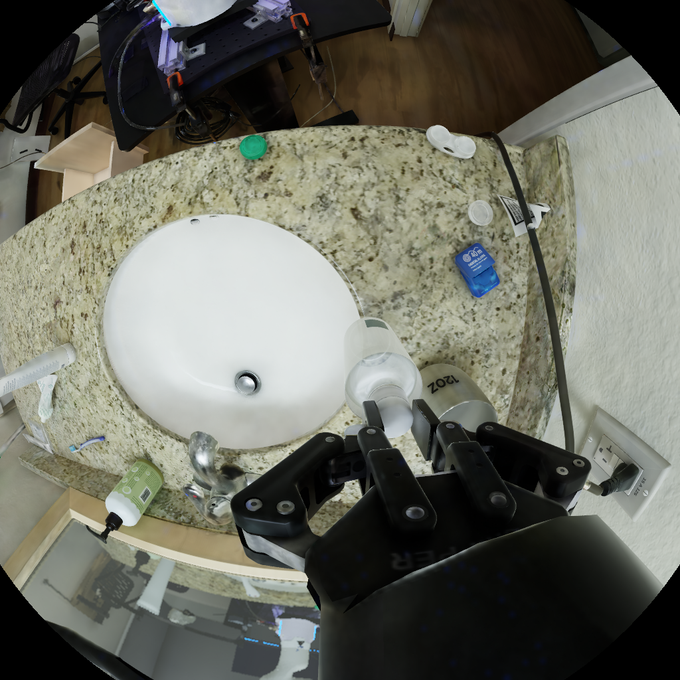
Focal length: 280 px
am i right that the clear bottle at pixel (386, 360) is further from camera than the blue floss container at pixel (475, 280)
no

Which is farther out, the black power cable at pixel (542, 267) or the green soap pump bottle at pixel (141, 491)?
the green soap pump bottle

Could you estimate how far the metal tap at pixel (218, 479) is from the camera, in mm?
319 millimetres

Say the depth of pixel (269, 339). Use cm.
49.0 centimetres

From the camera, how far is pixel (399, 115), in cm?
91.4 centimetres

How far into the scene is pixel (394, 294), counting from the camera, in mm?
320 millimetres

